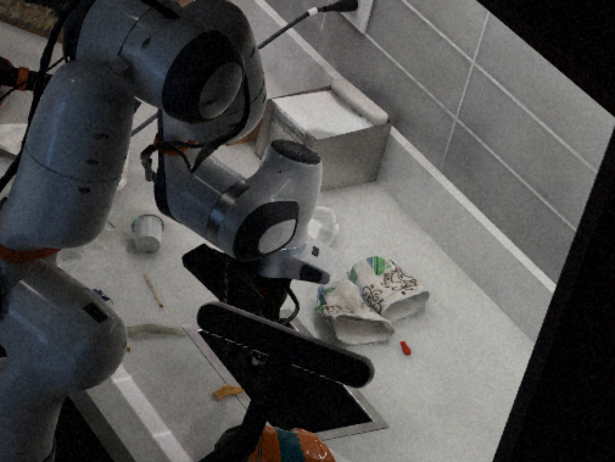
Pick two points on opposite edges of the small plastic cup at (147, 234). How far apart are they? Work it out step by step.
Physical size ≈ 5.9 cm
Edge pixels: (147, 214), (147, 253)
Apparent size = 253 - 214 = 39 px
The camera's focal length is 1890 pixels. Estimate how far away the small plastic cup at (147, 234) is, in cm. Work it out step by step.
Distance = focal length * physical size / apparent size = 1890 * 5.9 / 39 = 285.9 cm
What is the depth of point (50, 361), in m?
2.078
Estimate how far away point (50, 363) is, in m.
2.080
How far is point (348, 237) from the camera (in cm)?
306.1
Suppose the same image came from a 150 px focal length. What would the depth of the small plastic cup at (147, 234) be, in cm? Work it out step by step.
Distance = focal length * physical size / apparent size = 150 * 5.9 / 39 = 22.7 cm
